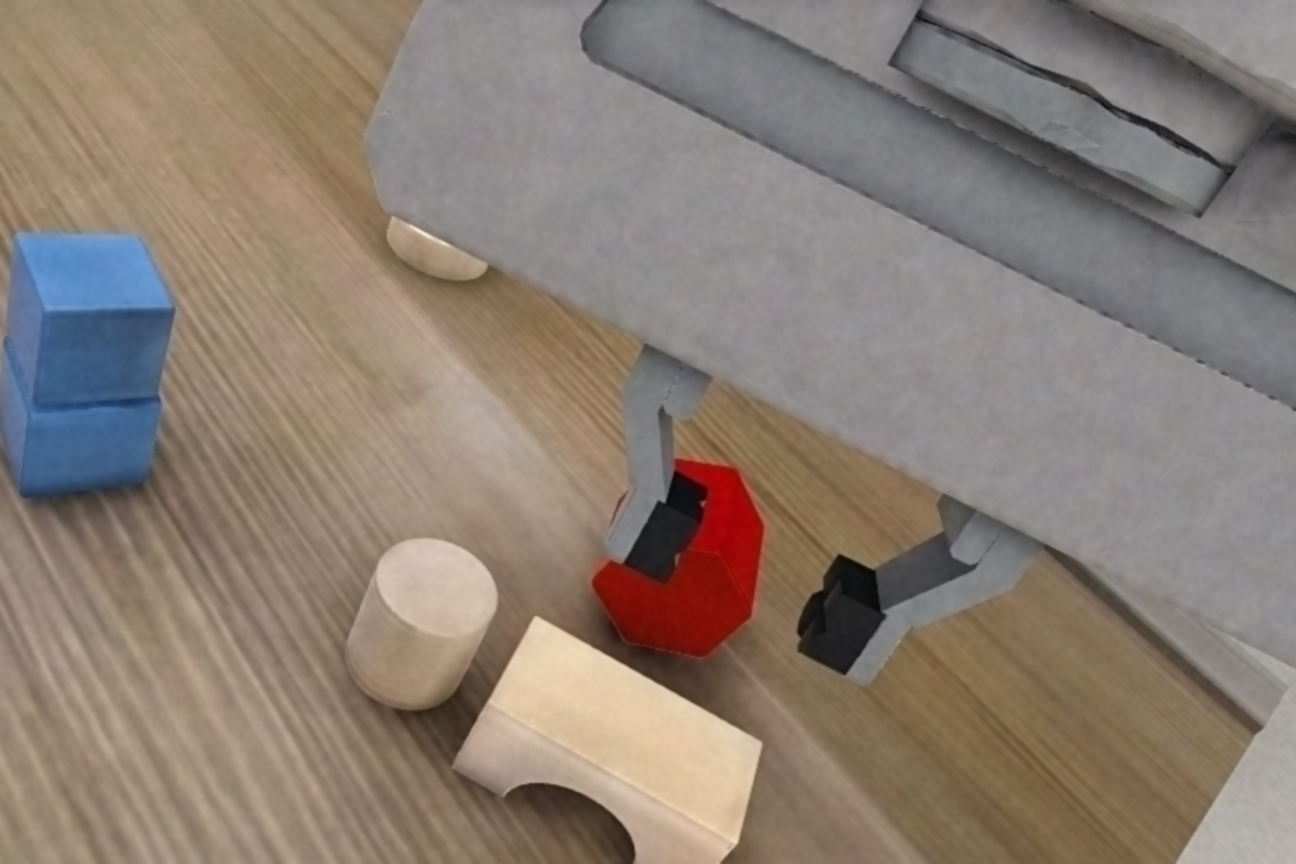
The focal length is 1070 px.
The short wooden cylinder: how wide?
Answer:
2.8 cm.
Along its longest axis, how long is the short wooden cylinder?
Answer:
4.0 cm.
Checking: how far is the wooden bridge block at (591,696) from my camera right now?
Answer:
23.9 cm.
